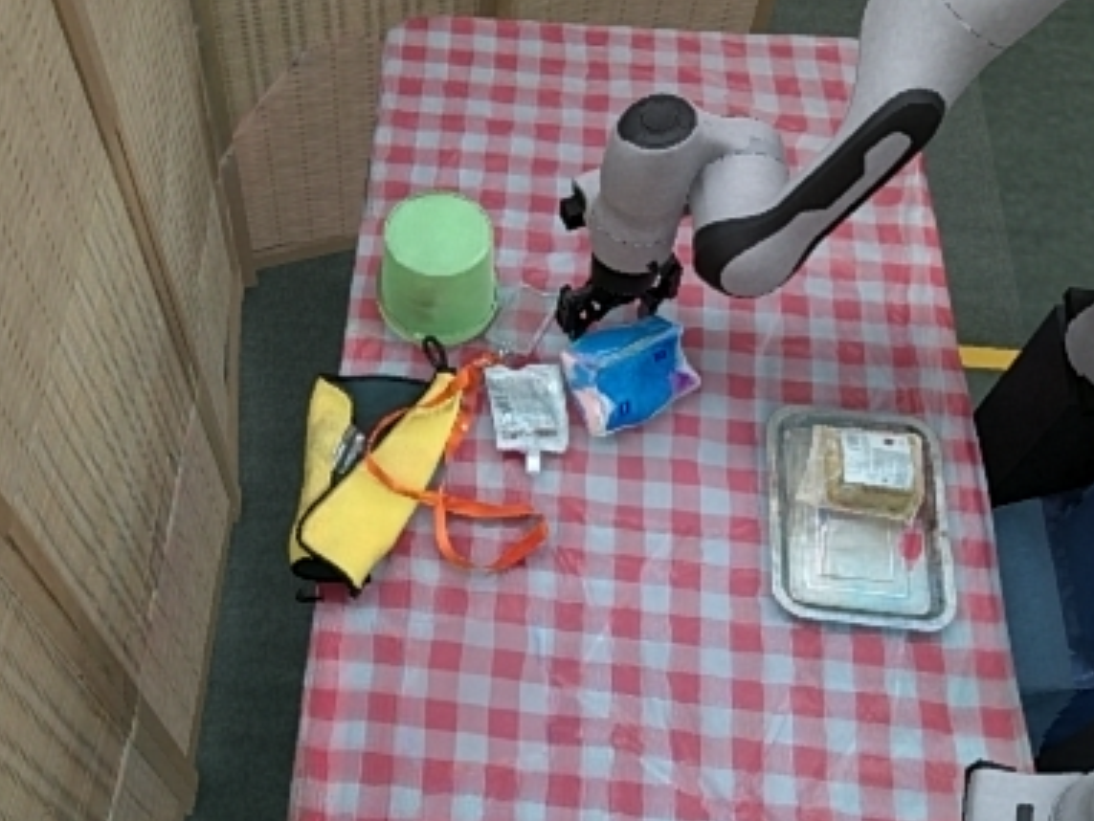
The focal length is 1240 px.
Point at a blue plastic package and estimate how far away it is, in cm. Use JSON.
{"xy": [607, 386], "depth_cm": 134.9}
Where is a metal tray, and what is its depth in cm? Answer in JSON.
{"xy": [816, 578], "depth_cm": 129.7}
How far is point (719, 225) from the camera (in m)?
1.126
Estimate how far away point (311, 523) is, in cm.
129.1
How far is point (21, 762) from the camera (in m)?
1.222
